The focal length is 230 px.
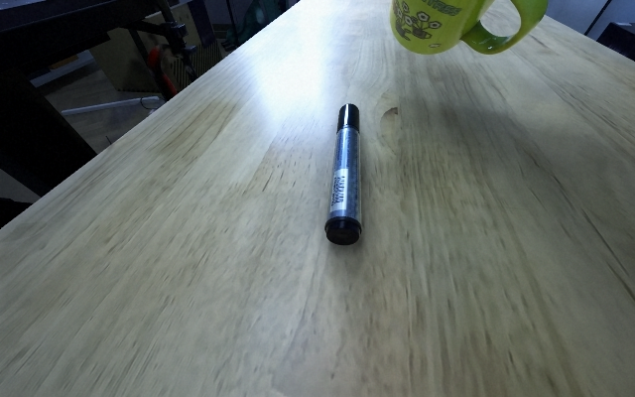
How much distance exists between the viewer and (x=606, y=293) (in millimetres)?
103

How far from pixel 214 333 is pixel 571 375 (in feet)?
0.45

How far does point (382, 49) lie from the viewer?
33.4cm

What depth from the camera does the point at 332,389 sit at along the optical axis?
0.279 ft

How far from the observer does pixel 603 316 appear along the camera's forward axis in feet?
0.32

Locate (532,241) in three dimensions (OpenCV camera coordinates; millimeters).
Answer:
(113, 23, 122)

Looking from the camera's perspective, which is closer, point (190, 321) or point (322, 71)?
point (190, 321)

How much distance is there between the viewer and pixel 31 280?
4.65 inches

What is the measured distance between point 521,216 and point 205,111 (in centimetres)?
26.6

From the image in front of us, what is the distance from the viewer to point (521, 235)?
0.12 metres

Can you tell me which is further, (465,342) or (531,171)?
(531,171)

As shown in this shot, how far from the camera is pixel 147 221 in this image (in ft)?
0.46

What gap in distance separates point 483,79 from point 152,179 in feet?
1.10

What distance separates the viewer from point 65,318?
10.5 centimetres

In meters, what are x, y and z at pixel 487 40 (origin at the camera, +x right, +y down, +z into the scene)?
(0.151, -0.140, 0.204)

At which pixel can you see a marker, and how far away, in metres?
(342, 225), 0.110 metres

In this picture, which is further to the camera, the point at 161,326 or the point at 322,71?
the point at 322,71

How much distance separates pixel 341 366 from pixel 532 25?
0.24m
